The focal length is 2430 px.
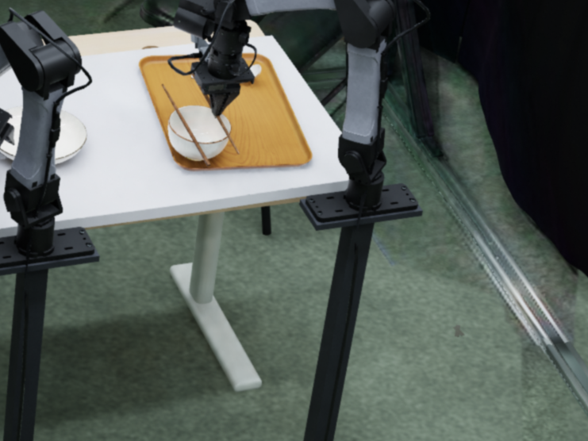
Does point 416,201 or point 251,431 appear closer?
point 416,201

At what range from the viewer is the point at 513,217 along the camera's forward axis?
217.80 inches

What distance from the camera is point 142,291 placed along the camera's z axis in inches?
202.78

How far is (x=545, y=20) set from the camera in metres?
5.26

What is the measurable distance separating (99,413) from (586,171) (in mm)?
1175

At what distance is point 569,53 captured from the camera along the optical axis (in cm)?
520.0

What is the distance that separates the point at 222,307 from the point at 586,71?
0.91 m

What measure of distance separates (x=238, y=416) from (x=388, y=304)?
0.52 m

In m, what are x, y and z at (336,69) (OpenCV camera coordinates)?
(0.104, -0.367, 5.914)

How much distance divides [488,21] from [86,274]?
1247 millimetres

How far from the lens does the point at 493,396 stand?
16.433 ft

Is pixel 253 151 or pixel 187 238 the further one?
pixel 187 238

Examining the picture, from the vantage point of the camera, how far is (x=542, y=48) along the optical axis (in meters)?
5.29

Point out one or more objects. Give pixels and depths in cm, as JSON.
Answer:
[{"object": "brown wooden chopstick", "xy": [206, 159], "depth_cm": 434.3}]

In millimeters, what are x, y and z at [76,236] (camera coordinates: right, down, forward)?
(-374, 28, 4190)

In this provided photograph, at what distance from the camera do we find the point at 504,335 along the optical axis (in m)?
5.18

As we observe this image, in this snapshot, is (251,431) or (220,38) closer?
(220,38)

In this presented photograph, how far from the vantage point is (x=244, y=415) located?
4.87m
